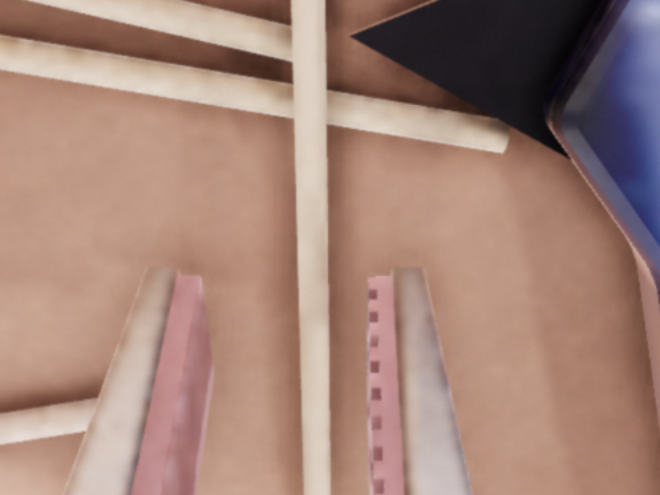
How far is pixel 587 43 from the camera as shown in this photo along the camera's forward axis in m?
0.115

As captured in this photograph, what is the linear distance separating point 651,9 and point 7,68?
0.275ft

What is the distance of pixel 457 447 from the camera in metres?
0.098

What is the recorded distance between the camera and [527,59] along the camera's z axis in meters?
0.120

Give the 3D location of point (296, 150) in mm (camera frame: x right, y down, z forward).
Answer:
(-5, -13, 126)

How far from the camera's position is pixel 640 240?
0.122 m

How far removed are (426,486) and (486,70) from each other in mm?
55

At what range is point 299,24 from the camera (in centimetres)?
11.8

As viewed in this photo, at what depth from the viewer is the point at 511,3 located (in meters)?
0.118

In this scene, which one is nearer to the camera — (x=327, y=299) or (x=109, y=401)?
(x=109, y=401)

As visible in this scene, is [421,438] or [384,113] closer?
[421,438]

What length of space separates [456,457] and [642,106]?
50 mm

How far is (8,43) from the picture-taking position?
0.125 m

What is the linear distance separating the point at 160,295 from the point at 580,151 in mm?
56

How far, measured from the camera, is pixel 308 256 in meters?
0.132

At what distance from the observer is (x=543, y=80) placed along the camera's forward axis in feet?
0.398

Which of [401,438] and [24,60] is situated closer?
[401,438]

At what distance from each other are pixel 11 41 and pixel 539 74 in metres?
0.071

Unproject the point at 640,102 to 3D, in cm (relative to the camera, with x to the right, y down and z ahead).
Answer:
(3.8, -1.8, 11.4)

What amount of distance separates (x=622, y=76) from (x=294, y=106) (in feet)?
0.138

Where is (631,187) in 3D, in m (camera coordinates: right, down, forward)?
(0.039, -0.008, 0.119)
